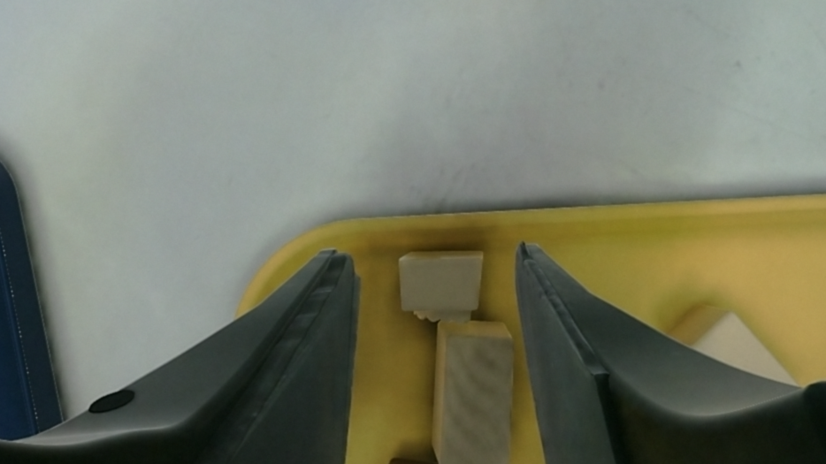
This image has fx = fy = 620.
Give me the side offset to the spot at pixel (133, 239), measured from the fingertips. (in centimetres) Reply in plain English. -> In the left-right direction, the spot at pixel (133, 239) is displaced from the claw by 8.9 cm to the left.
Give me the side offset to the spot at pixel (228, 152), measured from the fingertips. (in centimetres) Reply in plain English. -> In the left-right direction, the spot at pixel (228, 152) is displaced from the claw by 6.0 cm to the left.
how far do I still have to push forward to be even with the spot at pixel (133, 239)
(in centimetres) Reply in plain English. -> To be level with the spot at pixel (133, 239), the gripper must still advance 2.8 cm.
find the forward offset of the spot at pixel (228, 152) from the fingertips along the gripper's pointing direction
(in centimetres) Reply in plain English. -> For the fingertips to be even with the spot at pixel (228, 152), the arm must advance 4.7 cm.
